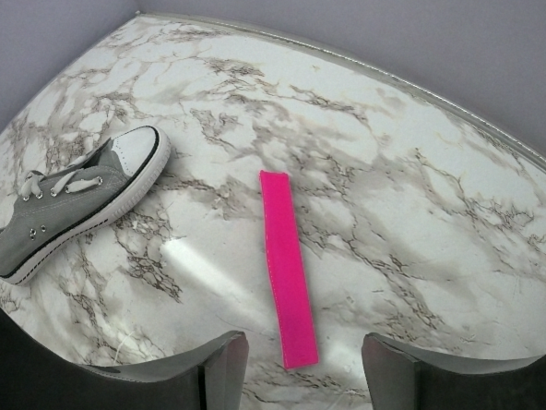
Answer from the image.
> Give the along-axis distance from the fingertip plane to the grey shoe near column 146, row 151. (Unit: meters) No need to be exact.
0.18 meters.
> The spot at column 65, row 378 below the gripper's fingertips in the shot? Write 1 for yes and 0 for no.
1.
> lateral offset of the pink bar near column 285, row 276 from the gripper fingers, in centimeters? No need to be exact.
1 centimeter left.
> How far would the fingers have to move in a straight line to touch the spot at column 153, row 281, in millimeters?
176 millimeters.
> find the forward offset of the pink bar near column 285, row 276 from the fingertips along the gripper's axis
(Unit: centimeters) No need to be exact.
9 centimeters.
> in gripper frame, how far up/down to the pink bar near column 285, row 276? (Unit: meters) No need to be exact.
Move 0.05 meters down.
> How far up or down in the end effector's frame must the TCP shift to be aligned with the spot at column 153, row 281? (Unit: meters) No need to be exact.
It's 0.07 meters down in the gripper's frame.
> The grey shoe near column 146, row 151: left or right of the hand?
Left.
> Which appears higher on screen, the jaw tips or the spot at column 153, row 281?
The spot at column 153, row 281 is higher in the photo.
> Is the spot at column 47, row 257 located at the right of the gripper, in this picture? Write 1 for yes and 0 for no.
0
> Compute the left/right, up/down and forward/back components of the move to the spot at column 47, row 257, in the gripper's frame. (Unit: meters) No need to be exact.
The gripper should go 0.26 meters left, 0.06 meters down and 0.11 meters forward.
